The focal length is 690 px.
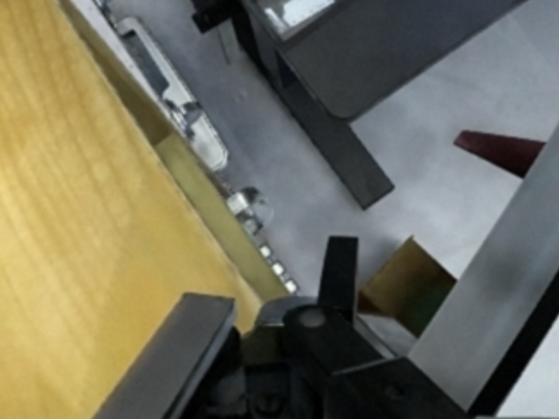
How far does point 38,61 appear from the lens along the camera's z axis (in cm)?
24.2

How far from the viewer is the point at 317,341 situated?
111mm

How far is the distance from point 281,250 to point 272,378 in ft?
3.653

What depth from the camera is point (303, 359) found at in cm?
11.2

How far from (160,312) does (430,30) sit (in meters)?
0.393

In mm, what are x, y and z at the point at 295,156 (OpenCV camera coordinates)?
(28, -96, 1255)

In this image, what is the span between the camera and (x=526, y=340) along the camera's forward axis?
220 mm

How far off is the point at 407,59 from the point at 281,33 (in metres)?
0.104

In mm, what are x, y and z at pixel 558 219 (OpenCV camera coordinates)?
(118, 4, 275)

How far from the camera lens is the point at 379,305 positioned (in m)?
1.065

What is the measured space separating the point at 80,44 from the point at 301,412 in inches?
6.83

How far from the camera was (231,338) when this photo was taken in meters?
0.116

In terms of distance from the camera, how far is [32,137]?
238 mm

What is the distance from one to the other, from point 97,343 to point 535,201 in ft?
0.813

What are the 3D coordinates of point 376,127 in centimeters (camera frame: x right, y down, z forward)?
(17.7, -15.2, 125.1)

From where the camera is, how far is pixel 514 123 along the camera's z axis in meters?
1.232

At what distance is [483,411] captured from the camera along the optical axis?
21.8 centimetres
